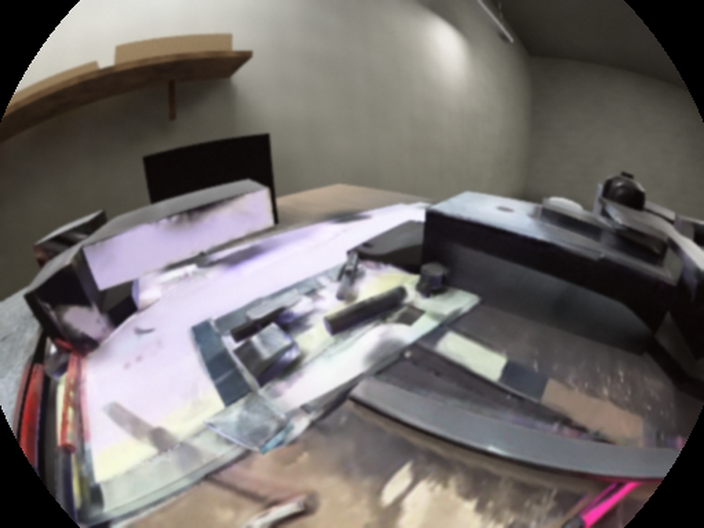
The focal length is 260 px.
| distance camera to pixel column 312, row 66 | 84 cm. |
| the dark grey bench equipment @ column 564, row 257 camera depth | 15 cm. |
| range to pixel column 574, row 458 | 7 cm. |
| pixel column 293, row 113 distance from viewpoint | 88 cm. |
| d(the dark grey bench equipment @ column 564, row 257, pixel column 543, row 487) | 15 cm. |
| camera depth of pixel column 543, row 487 | 7 cm. |
